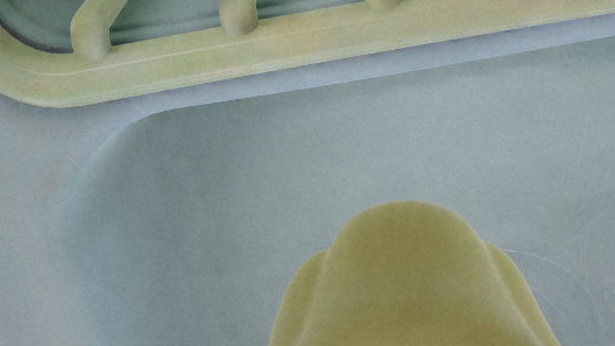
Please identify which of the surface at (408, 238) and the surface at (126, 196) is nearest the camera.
the surface at (408, 238)

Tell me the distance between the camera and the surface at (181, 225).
around 25.4cm

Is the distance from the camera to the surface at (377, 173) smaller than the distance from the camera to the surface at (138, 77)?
no

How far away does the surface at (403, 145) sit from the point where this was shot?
around 24.5cm

